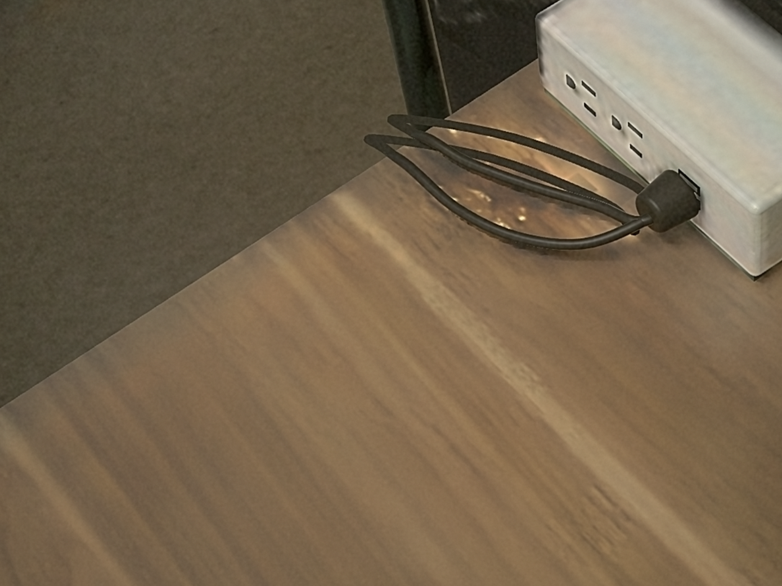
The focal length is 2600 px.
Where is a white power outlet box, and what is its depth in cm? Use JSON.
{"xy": [692, 47], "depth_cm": 105.6}
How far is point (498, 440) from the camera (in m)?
1.004
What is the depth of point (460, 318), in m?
1.042
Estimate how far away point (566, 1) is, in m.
1.078
